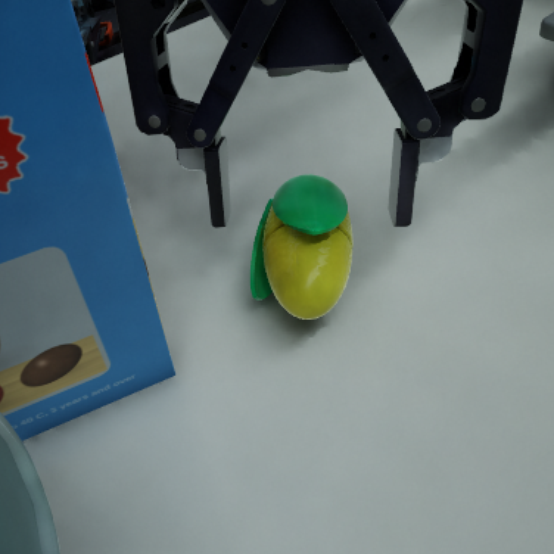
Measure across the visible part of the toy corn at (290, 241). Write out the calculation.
True span ≈ 4.5 cm
Opposite edges: (256, 233), (352, 257)
Apparent span = √((352 − 256)² + (257 − 233)²) = 99 px
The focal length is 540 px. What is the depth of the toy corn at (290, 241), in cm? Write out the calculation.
Distance from the camera = focal length × true span ÷ apparent span = 540 × 4.5 ÷ 99 = 24.5 cm
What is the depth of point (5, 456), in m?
0.116
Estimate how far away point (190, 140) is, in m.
0.222
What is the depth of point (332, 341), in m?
0.229
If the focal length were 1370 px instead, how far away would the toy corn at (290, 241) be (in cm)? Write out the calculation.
Distance from the camera = focal length × true span ÷ apparent span = 1370 × 4.5 ÷ 99 = 62.3 cm
